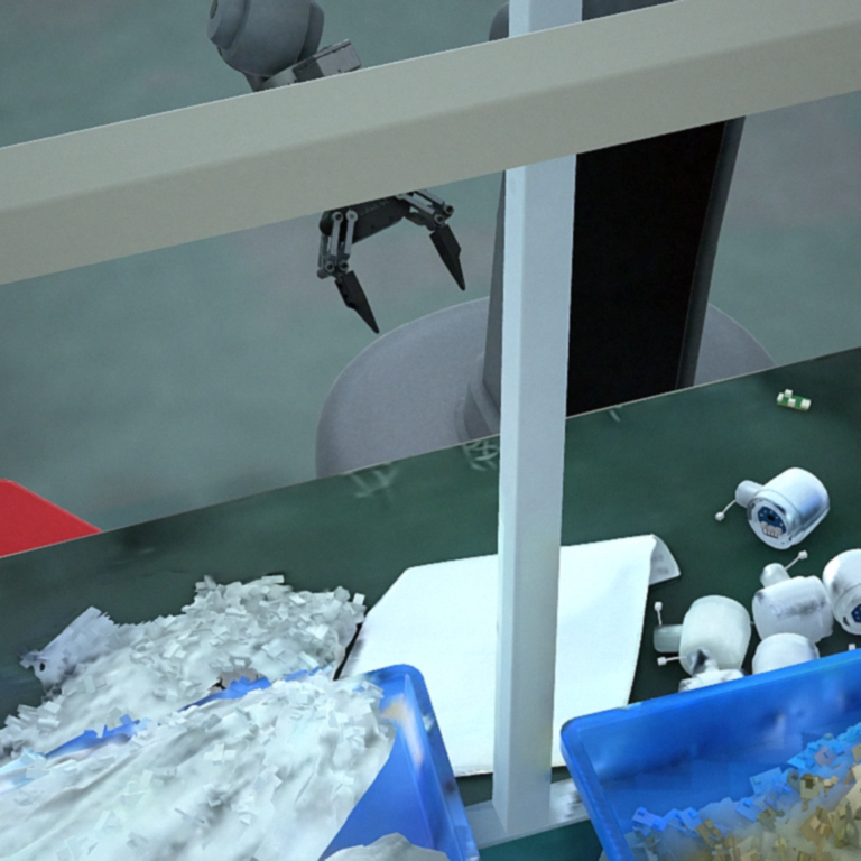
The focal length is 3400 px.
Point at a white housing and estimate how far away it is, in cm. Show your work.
Pixel: (786, 503)
Endpoints: (756, 534), (804, 470)
Span in the image = √((804 - 756)² + (534 - 470)²) = 80 px
Real span ≈ 7.3 cm
Depth = focal length × real span / span in the image = 3400 × 7.3 / 80 = 310.2 cm
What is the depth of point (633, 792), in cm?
286.4
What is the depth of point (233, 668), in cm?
291.5
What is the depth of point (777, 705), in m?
2.881
